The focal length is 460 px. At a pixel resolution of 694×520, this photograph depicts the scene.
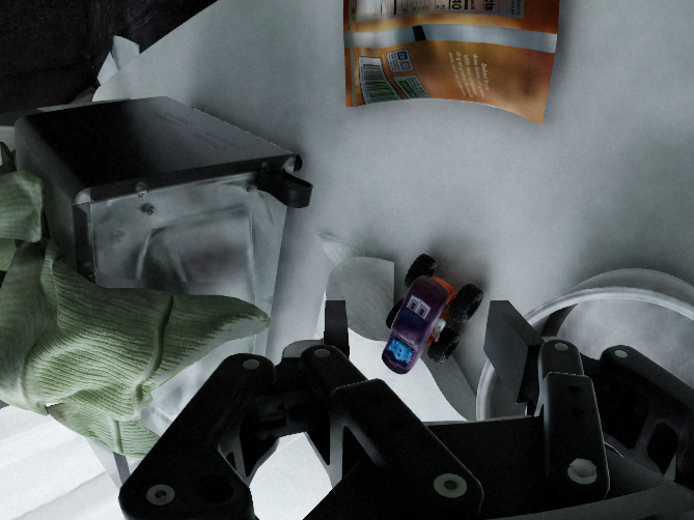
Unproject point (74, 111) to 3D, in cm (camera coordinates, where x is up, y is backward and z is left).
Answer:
(14.2, -36.8, 25.9)

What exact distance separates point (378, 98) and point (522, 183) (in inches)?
4.40

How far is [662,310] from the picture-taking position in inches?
8.77

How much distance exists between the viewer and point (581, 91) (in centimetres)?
23.1

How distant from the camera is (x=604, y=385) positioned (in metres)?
0.112

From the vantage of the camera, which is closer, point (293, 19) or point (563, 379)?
point (563, 379)

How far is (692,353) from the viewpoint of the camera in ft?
0.701

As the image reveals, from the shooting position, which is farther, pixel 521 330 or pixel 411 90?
pixel 411 90

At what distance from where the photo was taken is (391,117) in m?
0.322

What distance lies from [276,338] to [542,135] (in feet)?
1.116

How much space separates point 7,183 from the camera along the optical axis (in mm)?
256

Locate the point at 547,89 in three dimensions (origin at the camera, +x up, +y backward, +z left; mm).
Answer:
(95, -226, -111)

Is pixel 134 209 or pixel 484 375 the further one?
pixel 134 209

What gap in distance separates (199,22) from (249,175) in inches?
9.57

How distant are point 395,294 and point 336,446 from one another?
0.267 meters

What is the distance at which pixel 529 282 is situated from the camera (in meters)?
0.284

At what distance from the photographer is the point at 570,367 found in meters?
0.110
